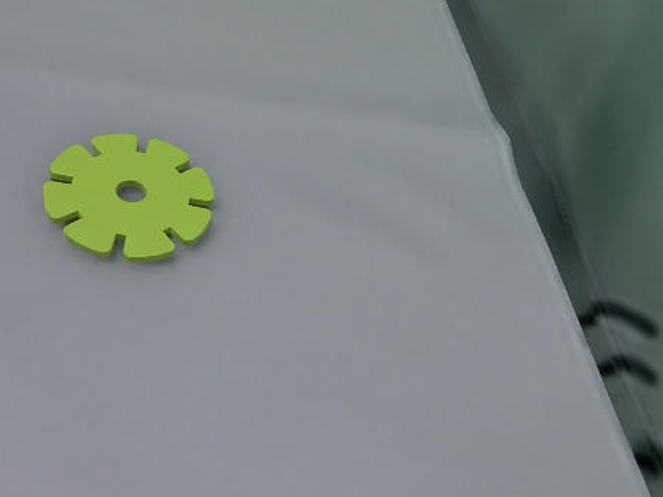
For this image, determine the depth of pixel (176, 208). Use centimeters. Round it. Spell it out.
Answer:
Thirteen centimetres
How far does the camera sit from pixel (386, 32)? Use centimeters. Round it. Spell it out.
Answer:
Twenty centimetres
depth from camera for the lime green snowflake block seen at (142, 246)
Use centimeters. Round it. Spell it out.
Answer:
Thirteen centimetres
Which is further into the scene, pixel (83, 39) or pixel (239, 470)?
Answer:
Pixel (83, 39)
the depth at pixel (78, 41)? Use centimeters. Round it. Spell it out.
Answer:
Sixteen centimetres
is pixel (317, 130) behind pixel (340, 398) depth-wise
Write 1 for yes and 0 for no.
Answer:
1
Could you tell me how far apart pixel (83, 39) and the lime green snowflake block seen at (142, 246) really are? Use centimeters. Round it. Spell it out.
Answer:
Seven centimetres
